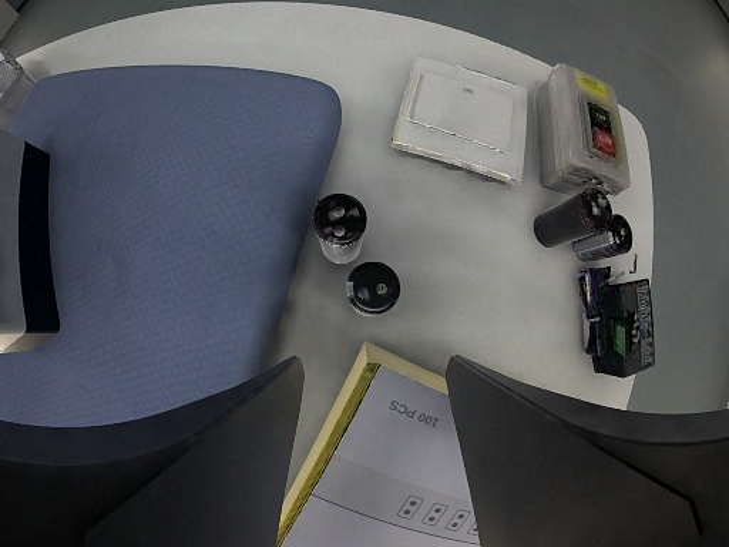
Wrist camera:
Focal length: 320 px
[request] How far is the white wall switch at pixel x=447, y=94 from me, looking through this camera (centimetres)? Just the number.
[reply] 19.4
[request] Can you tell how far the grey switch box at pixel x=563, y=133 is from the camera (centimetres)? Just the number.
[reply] 17.7
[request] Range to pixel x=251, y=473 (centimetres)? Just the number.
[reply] 5.3
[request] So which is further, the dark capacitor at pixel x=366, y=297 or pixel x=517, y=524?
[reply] dark capacitor at pixel x=366, y=297
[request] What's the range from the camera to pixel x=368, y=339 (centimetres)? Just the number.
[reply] 20.4
